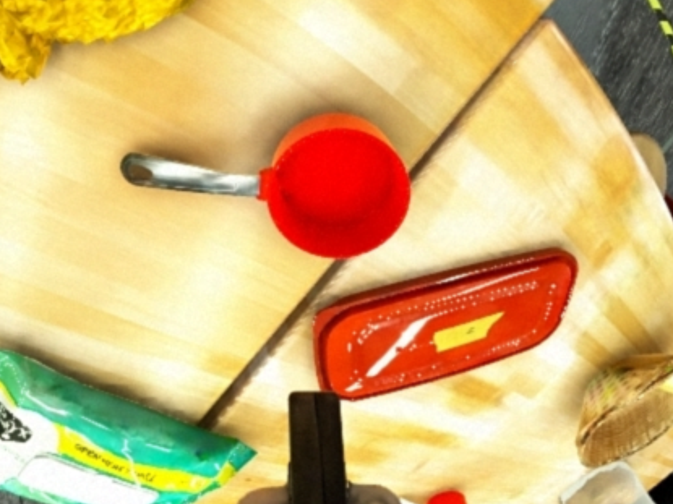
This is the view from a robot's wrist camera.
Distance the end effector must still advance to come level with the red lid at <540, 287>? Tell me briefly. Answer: Still 8.2 in.
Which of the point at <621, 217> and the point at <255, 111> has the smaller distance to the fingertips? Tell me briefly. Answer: I'd say the point at <255, 111>.
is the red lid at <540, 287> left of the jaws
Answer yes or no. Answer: no
